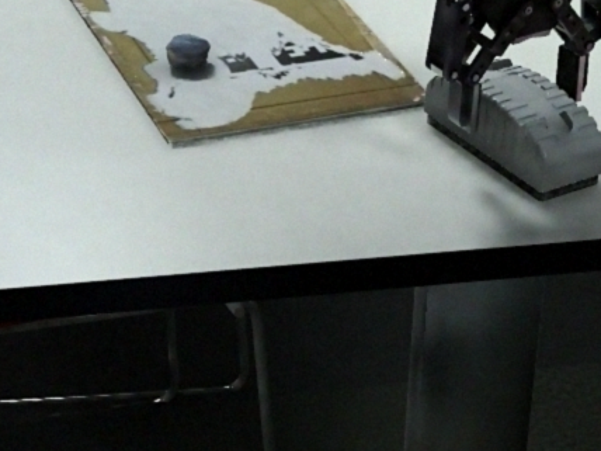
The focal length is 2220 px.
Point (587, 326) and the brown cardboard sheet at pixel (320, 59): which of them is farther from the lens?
Point (587, 326).
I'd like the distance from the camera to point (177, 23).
5.7 feet.
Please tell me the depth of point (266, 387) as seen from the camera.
6.7 feet.
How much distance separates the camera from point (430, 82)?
5.3 feet.
